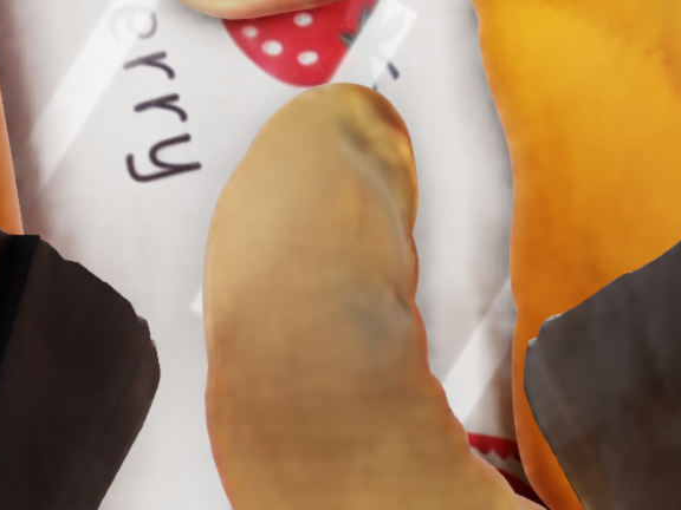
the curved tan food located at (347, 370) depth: 11.4 cm
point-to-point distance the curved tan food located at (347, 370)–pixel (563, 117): 6.1 cm
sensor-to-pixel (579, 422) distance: 8.4 cm
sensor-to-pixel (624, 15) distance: 11.8 cm
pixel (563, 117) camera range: 12.2 cm
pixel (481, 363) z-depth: 15.1 cm
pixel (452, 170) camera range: 15.0 cm
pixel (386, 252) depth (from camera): 11.9 cm
